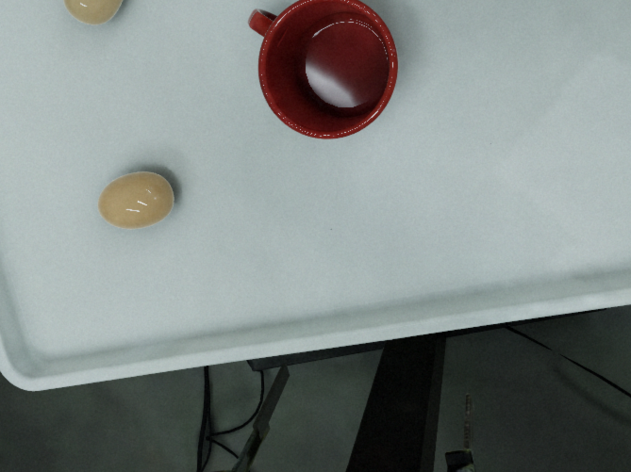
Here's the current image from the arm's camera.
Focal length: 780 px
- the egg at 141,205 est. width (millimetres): 61
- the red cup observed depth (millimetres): 589
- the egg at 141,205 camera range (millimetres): 605
